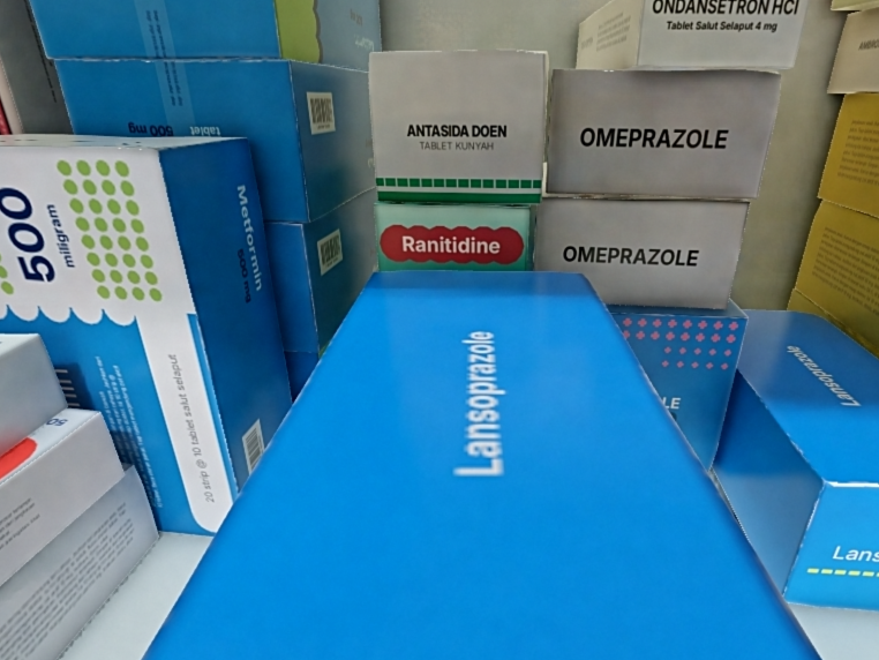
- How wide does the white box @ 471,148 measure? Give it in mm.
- 68 millimetres.
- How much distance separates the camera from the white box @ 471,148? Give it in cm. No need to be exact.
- 22 centimetres.
